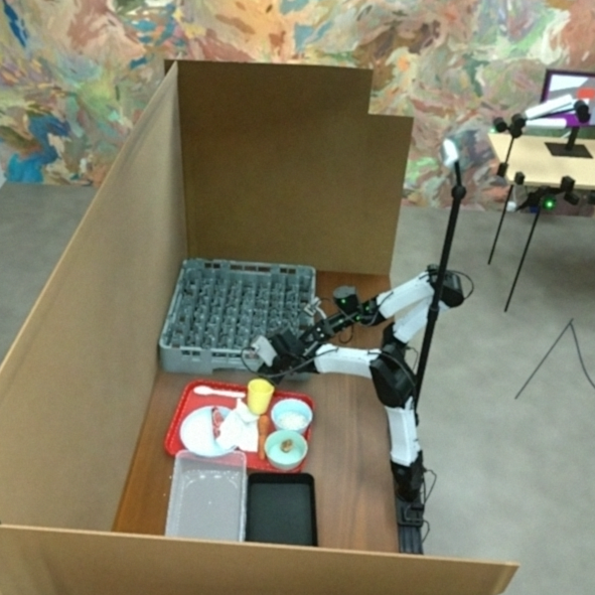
What is the distance between the camera and the light blue bowl at (282,406)?
6.6 ft.
Please compute the straight-line distance between the surface at (482,386) and the yellow cup at (255,398).
5.4 ft.
Of the surface at (587,407) and the yellow cup at (255,398), which has the smaller depth?
The yellow cup at (255,398).
Estimate the distance from the camera to the gray dishwasher rack at (210,363).
6.9 ft.
What is the distance between the gray dishwasher rack at (210,363) and the white crumpled napkin at (237,425), measured point to point?
0.8 ft.
From where this photo was taken, how far away is the white crumpled napkin at (237,425)?
6.4 ft.
For the surface at (482,386) and the surface at (208,330), whose distance to the camera is larger?
The surface at (482,386).
